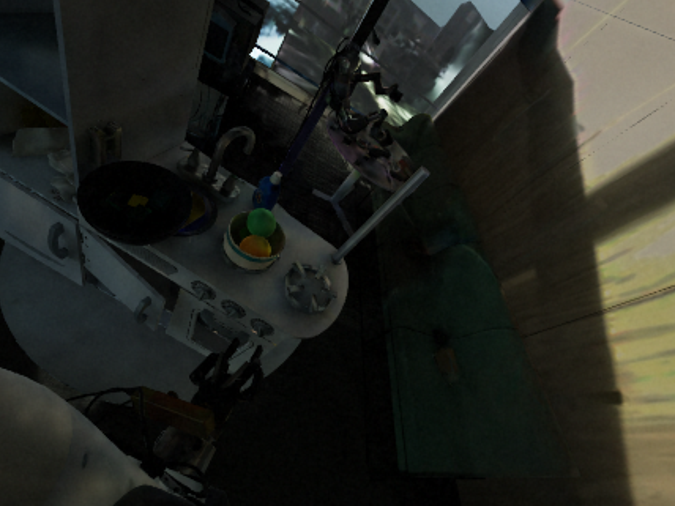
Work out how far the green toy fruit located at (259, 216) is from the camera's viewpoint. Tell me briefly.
Around 586 mm.
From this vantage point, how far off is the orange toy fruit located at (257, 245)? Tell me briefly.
582 mm or so.
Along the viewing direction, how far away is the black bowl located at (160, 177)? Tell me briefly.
Close to 575 mm.
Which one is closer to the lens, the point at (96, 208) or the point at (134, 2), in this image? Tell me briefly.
Closer: the point at (134, 2)
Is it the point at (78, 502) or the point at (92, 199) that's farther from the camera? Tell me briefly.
My answer is the point at (92, 199).
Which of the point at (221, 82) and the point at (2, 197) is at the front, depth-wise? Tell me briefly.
I'd say the point at (2, 197).
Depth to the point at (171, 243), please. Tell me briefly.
The camera is 584 mm from the point at (171, 243).
